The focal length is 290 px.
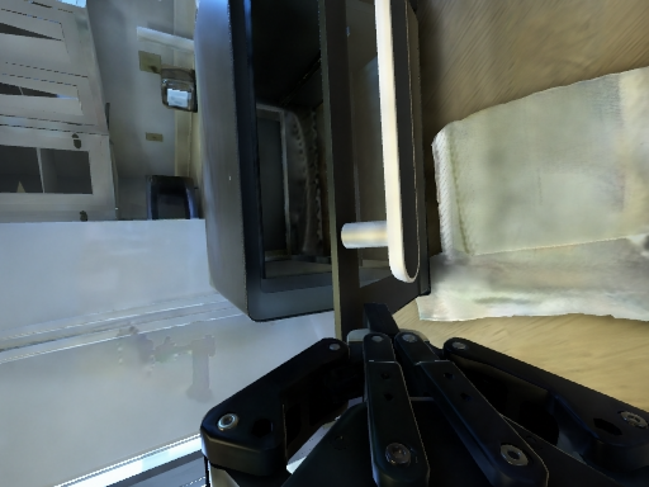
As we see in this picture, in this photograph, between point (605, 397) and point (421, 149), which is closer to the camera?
point (605, 397)

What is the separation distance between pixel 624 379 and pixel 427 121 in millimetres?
272

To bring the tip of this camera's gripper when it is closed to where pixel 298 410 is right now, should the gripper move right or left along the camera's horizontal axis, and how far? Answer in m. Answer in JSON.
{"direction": "left", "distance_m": 0.037}

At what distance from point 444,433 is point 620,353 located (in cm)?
20.5

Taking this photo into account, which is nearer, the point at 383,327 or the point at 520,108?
the point at 383,327

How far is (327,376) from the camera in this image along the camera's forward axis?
11.1 centimetres

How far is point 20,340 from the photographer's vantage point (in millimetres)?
913

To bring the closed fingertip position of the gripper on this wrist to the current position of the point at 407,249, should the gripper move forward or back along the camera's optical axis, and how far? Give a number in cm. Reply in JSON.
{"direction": "back", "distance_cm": 3.6}

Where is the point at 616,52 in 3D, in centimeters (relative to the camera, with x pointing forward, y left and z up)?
(18.6, -19.0, 12.4)

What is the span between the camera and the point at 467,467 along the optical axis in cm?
6.8

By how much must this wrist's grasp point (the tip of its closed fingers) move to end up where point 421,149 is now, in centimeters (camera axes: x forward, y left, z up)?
(12.5, -7.0, 13.9)

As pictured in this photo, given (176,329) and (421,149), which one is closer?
(421,149)

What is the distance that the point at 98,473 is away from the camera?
0.836m

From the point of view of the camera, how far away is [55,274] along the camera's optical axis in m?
1.059

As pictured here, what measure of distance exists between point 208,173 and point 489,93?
308 mm

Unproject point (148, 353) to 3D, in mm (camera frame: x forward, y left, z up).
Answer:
(1020, 623, -389)

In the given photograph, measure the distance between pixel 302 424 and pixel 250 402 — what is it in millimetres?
25

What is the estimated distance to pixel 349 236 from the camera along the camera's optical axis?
0.476 feet

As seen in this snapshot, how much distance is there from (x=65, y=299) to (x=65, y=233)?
30.1 centimetres

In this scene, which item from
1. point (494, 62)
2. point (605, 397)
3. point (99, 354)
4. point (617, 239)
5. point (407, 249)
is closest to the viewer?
point (605, 397)

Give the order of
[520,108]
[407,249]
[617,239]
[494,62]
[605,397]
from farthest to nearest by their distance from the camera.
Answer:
[494,62]
[520,108]
[617,239]
[407,249]
[605,397]

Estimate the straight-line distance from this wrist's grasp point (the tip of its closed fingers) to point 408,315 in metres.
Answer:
0.213

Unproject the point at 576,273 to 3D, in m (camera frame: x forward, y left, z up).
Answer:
(0.201, -0.176, -0.021)

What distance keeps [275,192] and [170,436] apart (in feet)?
3.037

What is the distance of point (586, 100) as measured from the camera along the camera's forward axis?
0.193 m

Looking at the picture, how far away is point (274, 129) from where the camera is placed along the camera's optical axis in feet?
1.462

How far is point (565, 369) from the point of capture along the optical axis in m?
0.220
